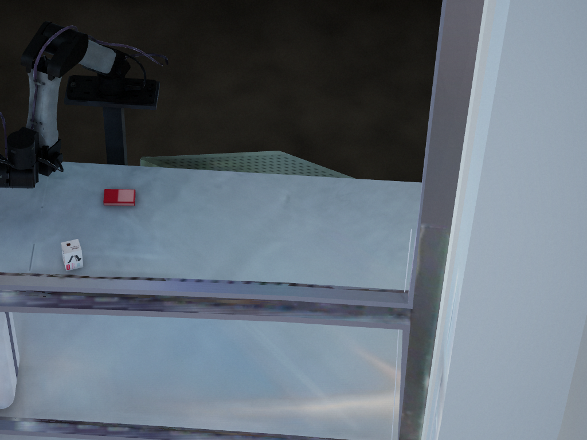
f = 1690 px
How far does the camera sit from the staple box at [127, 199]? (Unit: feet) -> 12.0 ft
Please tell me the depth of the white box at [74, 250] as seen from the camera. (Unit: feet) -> 11.5 ft
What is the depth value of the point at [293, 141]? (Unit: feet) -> 15.2 ft
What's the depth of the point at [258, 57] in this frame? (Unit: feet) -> 15.9 ft
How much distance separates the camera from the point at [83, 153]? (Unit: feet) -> 15.0 ft
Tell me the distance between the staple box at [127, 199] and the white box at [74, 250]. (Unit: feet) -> 0.7 ft
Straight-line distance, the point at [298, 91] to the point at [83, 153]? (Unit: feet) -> 2.1 ft
